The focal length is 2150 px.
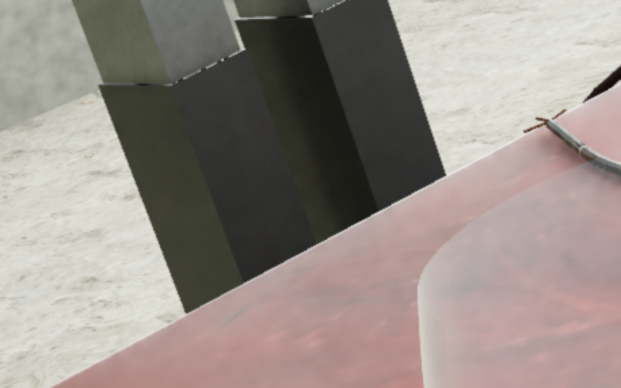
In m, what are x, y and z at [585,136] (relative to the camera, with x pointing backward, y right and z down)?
(-0.665, 0.085, -0.018)

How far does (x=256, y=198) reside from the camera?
1.140m

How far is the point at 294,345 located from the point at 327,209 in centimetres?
65.5

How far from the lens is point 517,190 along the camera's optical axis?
0.637 metres

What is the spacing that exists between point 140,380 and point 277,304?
0.048m

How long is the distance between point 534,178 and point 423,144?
55.6 cm

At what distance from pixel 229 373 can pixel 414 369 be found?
6.3 centimetres

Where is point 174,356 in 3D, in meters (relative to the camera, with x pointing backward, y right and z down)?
(-0.599, -0.038, 0.045)

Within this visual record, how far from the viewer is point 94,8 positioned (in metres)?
1.144

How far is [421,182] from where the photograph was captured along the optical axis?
1.198m

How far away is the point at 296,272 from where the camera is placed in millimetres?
634

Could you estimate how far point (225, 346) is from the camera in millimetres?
592

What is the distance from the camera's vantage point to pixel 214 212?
1.129 meters

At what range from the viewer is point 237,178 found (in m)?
1.133

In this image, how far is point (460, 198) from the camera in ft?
2.126

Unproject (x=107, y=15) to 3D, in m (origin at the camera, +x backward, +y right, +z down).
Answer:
(-1.135, -0.106, -0.093)

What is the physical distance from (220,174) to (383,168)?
0.104 metres
